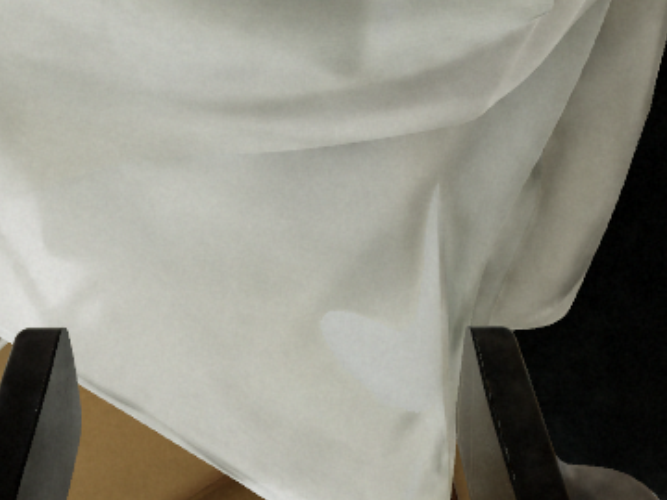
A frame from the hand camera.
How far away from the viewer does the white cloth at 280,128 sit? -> Depth: 7.2 inches.
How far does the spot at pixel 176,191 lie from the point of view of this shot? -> It's roughly 9.4 inches from the lens.
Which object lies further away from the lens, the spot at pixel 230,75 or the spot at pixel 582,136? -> The spot at pixel 582,136 is more distant.
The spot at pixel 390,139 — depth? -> The spot at pixel 390,139 sits about 7.8 inches away.
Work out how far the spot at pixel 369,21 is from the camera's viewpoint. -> 5.5 inches from the camera.
